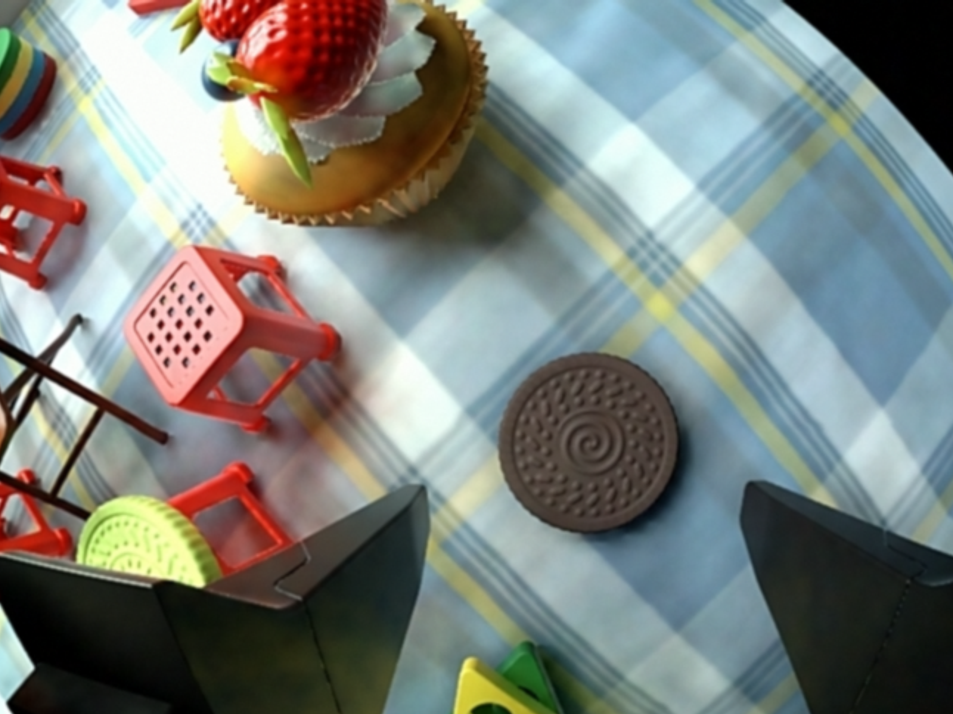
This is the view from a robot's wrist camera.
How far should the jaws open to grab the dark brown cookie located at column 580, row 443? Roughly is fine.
Approx. 0.05 meters

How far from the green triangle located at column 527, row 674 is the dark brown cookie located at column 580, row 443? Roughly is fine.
Approx. 0.06 meters

